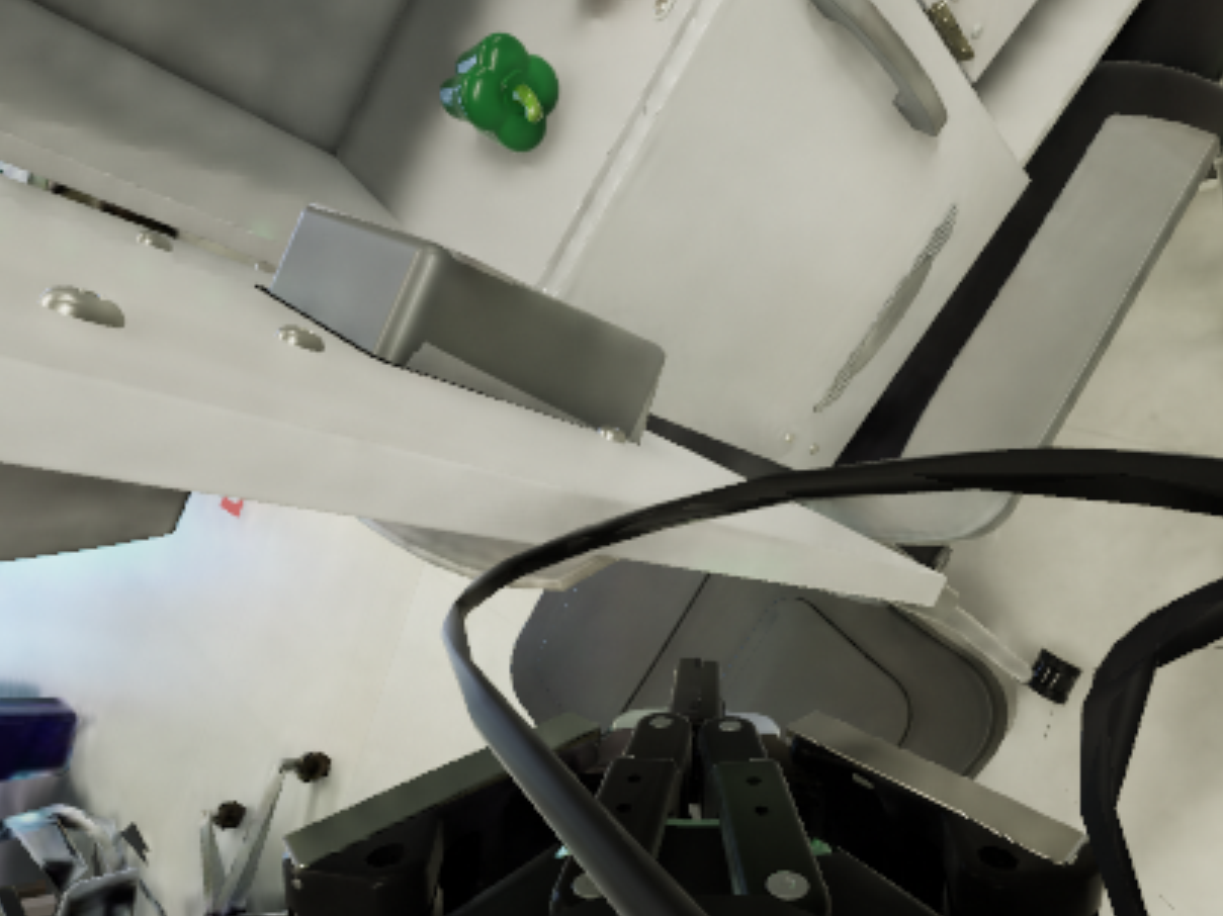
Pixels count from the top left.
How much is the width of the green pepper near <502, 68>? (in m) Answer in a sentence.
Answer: The green pepper near <502, 68> is approximately 0.051 m in width.
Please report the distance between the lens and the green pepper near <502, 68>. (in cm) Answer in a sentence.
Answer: Relative to the camera, the green pepper near <502, 68> sits at a depth of 36.1 cm.
